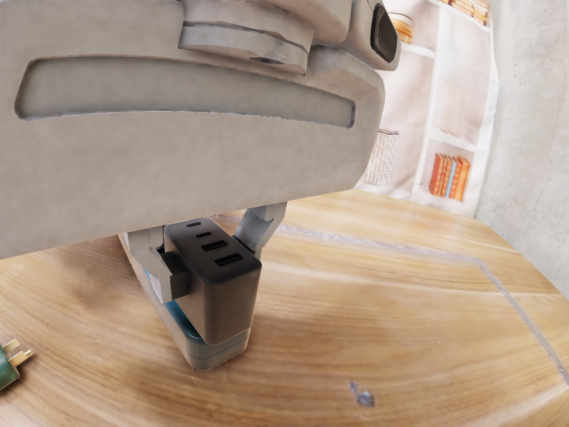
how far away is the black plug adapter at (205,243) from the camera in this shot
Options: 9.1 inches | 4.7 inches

4.7 inches

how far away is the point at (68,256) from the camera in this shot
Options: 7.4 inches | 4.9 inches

7.4 inches

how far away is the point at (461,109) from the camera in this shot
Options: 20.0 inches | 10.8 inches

20.0 inches

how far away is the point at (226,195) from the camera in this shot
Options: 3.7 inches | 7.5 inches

3.7 inches

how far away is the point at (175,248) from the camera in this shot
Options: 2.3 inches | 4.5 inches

4.5 inches

